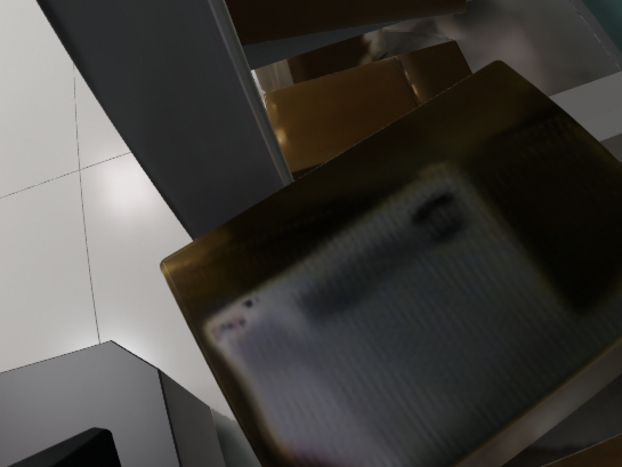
Is it the small brown box at (x=334, y=304) or point (x=248, y=16) that's closer to the camera?
Answer: The small brown box at (x=334, y=304).
Is it point (x=203, y=361) or point (x=563, y=251) that's closer to the camera?
Answer: Point (x=563, y=251).
Is it point (x=388, y=233) or point (x=584, y=349) that's closer to the camera?
Answer: Point (x=584, y=349).
